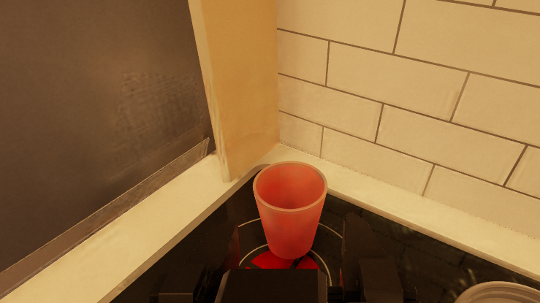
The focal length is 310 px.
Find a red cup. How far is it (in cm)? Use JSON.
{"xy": [286, 225], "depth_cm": 17.5}
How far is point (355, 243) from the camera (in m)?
0.128
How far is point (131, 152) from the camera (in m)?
0.389
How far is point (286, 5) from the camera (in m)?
0.235
